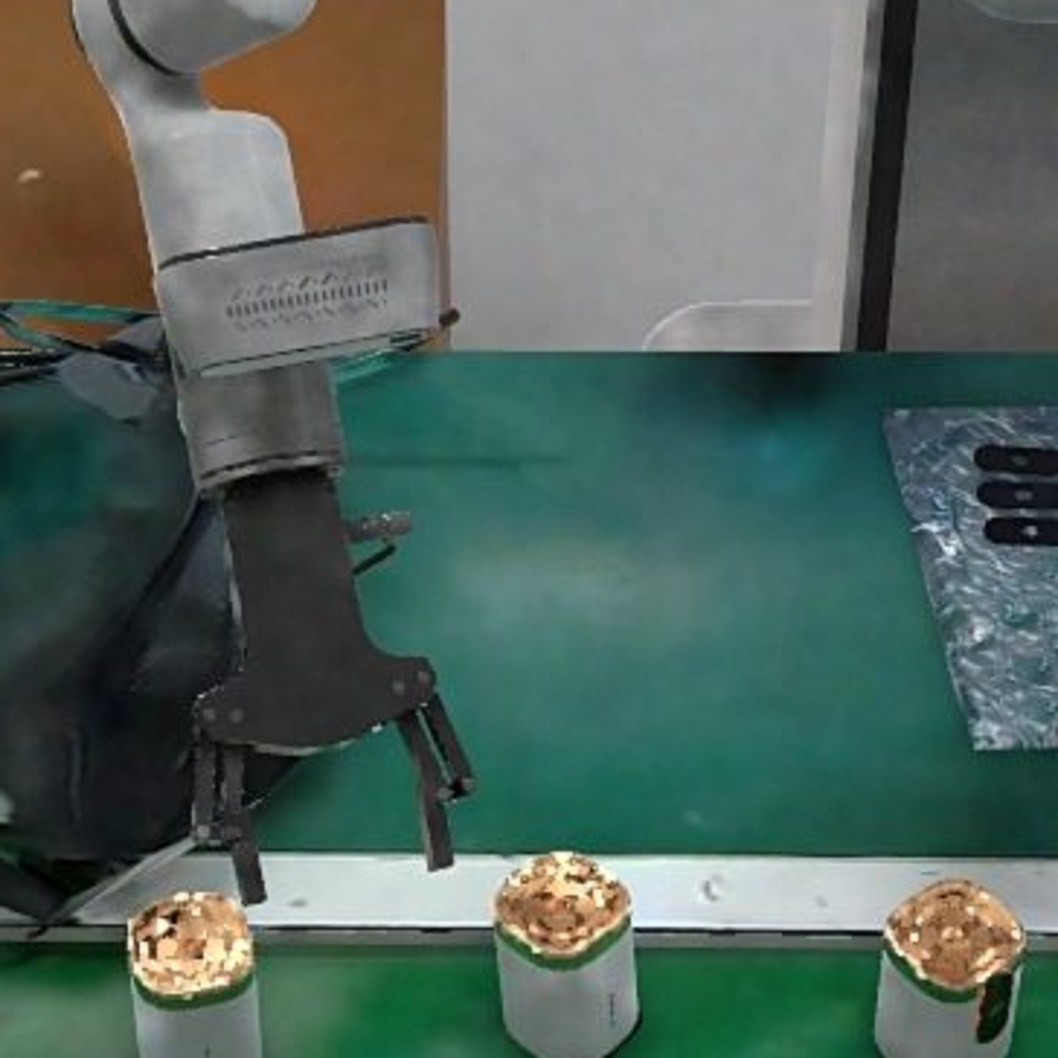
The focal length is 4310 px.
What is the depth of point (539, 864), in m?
1.735
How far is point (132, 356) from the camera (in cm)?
190.9
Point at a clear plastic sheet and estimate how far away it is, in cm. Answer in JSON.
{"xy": [1042, 678], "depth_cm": 186.9}
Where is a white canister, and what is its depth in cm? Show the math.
Location: (571, 931)
Edge pixels: (497, 964), (633, 957)
Span in pixels = √((633 − 497)² + (964 − 957)²) = 136 px
Real span ≈ 5.5 cm
Distance from the camera = focal length × real span ÷ span in pixels = 4310 × 5.5 ÷ 136 = 174.3 cm
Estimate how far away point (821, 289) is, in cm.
224.6
